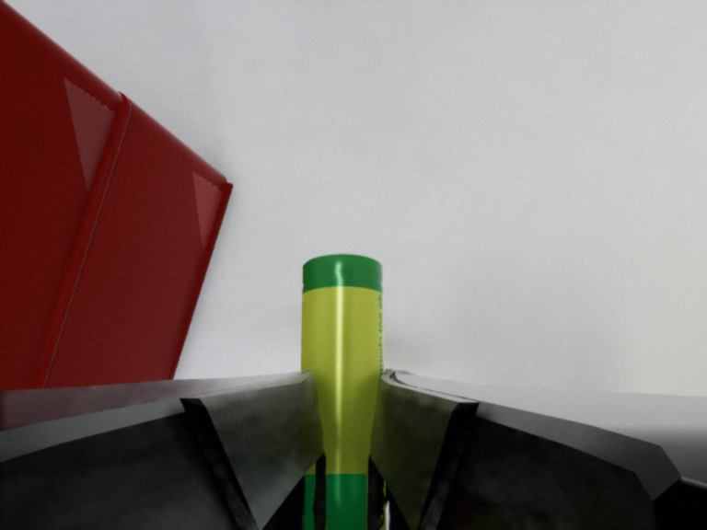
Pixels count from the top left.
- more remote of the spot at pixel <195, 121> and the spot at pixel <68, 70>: spot at pixel <195, 121>
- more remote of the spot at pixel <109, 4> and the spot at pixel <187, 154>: spot at pixel <109, 4>
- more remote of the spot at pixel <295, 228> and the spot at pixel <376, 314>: spot at pixel <295, 228>
